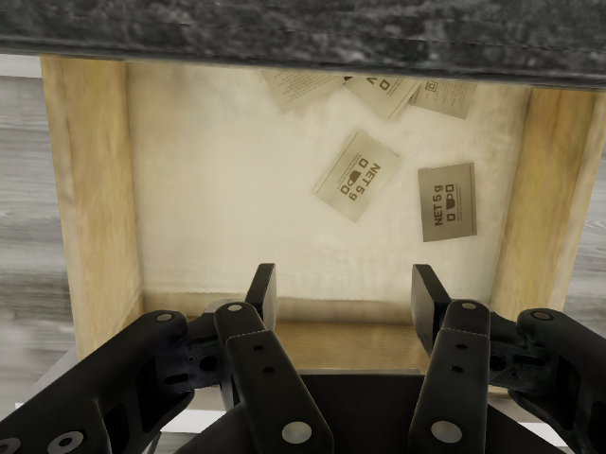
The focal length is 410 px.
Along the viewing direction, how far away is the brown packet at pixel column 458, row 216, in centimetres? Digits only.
33.1
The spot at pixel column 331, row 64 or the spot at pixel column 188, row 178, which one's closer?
spot at pixel column 331, row 64
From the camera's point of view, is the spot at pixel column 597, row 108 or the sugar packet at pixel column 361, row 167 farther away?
sugar packet at pixel column 361, row 167
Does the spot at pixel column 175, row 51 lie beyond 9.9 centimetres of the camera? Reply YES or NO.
YES
